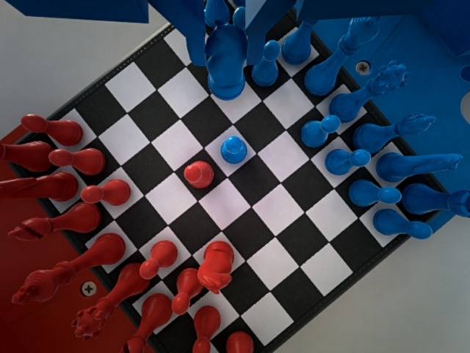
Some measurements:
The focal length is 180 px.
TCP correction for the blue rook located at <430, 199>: 11 cm to the right; 6 cm down.
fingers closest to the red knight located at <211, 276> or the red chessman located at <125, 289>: The red knight.
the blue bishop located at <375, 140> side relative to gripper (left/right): Right.
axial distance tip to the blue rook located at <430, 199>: 2 cm.
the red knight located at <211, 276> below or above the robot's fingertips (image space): Below.
